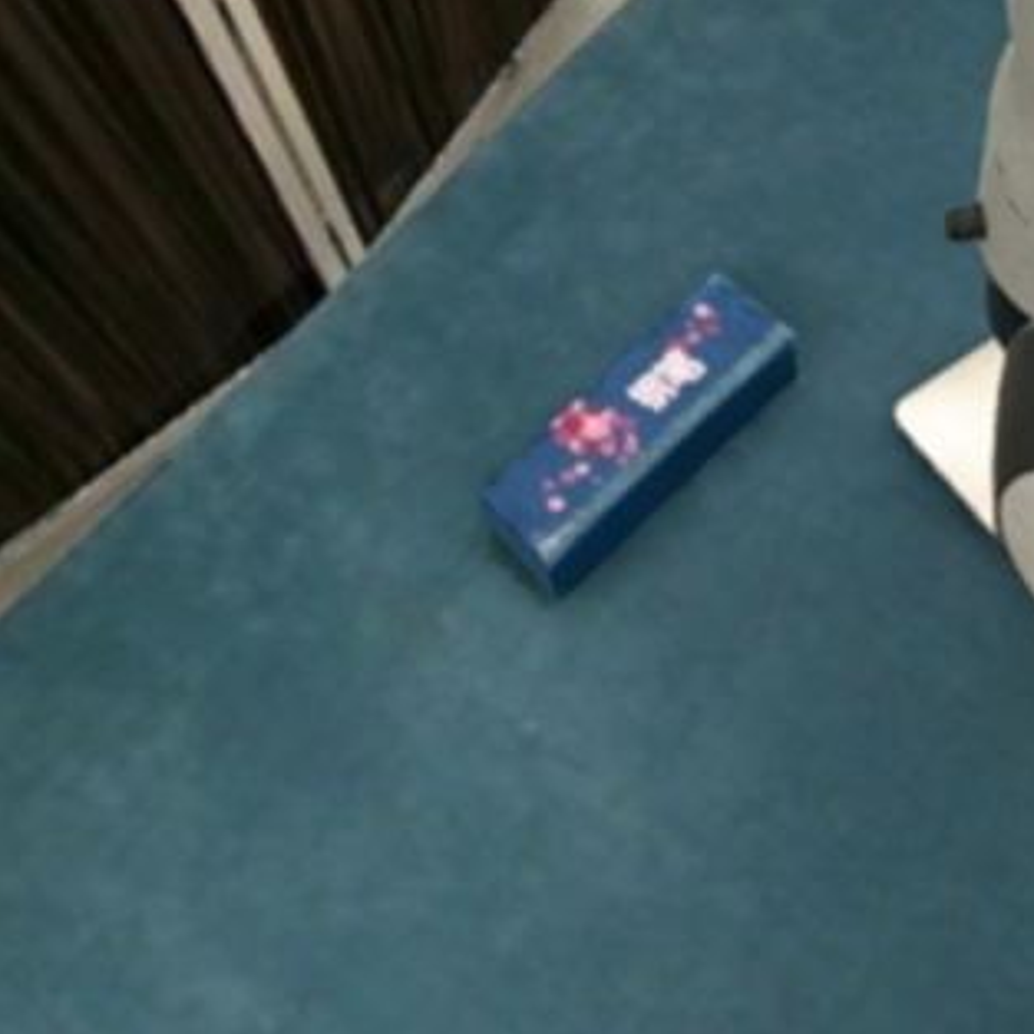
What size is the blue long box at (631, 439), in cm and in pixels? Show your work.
Physical size ≈ 16.4 cm
Endpoints: (515, 551), (768, 310)
Size in the image = √((768 − 515)² + (551 − 310)²) = 349 px
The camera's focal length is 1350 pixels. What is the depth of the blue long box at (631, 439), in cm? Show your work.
Distance from the camera = focal length × physical size ÷ size in the image = 1350 × 16.4 ÷ 349 = 63.4 cm
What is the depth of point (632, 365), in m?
0.62
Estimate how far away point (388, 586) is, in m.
0.64
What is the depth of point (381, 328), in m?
0.69
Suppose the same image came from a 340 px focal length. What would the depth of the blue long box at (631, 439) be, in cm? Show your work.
Distance from the camera = focal length × physical size ÷ size in the image = 340 × 16.4 ÷ 349 = 16.0 cm
